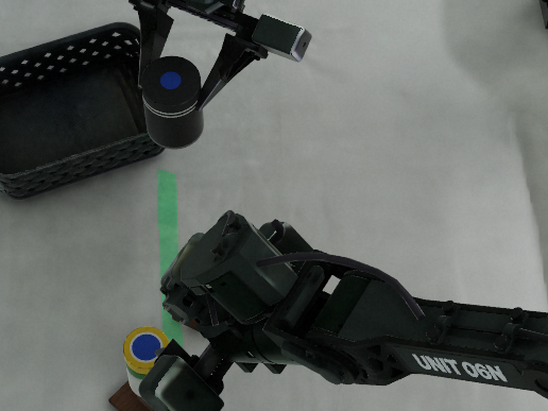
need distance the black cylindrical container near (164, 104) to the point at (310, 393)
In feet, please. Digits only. 1
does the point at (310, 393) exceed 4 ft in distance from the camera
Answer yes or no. yes
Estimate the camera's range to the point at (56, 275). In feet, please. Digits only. 5
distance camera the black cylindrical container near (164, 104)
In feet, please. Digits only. 5
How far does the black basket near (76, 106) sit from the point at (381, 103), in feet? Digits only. 1
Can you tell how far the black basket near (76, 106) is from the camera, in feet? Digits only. 5
